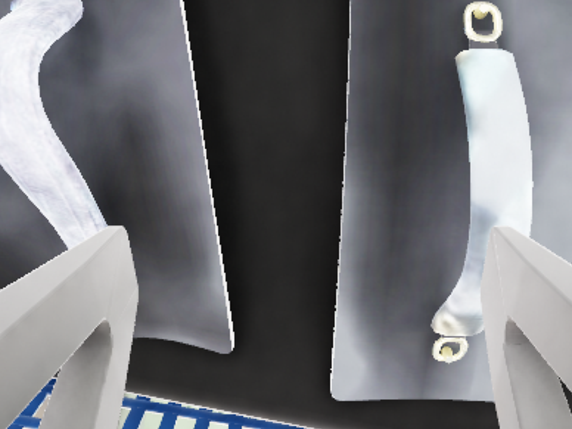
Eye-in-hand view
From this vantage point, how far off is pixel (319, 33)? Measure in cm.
35.5 cm
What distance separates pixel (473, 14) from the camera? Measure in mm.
337 mm
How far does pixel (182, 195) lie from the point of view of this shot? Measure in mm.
335 mm
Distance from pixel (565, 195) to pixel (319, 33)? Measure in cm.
14.9 cm
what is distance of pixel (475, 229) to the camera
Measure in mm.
308 mm
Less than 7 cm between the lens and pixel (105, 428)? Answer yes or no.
no
